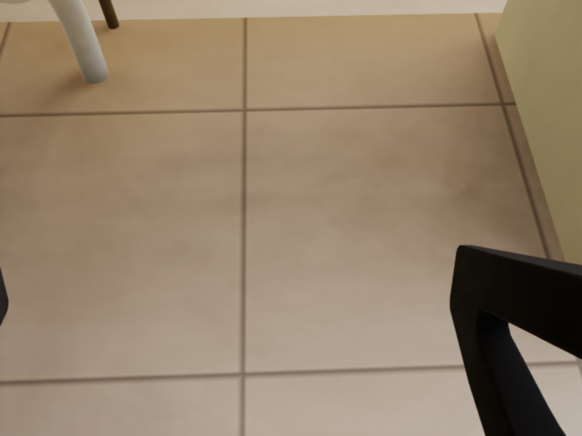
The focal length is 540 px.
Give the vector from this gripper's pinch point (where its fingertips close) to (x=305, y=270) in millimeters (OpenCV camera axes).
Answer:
(33, 62, 643)

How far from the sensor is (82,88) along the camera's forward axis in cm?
91.1

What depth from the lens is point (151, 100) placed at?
0.899 m

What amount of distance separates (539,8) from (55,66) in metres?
0.798

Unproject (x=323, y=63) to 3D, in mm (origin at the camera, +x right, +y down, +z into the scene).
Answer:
(58, -271, 943)

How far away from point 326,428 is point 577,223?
1.413 feet

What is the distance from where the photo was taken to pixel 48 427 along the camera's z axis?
64.8cm

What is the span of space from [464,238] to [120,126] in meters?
0.565

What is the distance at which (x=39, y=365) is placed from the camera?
0.684m

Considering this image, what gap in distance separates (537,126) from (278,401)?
56.5 cm

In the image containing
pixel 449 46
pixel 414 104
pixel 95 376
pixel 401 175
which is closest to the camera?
pixel 95 376

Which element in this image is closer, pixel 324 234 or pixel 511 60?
pixel 324 234

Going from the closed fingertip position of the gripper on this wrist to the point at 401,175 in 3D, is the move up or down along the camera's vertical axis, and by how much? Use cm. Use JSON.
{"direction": "up", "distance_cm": 7.8}

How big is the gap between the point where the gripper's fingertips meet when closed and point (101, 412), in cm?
63.4

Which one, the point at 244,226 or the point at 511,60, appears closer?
the point at 244,226

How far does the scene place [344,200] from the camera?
0.807 meters

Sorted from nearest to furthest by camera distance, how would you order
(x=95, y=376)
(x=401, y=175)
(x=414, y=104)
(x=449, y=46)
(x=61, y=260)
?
(x=95, y=376) < (x=61, y=260) < (x=401, y=175) < (x=414, y=104) < (x=449, y=46)

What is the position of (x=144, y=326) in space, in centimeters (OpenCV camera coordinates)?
(-19.4, 14.4, 70.9)

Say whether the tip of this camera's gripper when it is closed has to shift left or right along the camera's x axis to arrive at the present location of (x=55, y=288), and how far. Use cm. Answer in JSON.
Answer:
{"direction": "left", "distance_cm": 31.0}

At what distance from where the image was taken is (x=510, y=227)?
78.6 centimetres

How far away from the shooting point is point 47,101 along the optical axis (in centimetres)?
89.7

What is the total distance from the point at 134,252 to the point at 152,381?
18.6cm

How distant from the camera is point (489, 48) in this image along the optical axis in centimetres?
96.4

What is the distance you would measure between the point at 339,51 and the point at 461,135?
0.871ft

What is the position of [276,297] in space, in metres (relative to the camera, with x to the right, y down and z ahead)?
(-0.020, 0.108, 0.731)

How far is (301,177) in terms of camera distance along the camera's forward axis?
82.6cm

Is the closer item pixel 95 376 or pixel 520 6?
pixel 95 376
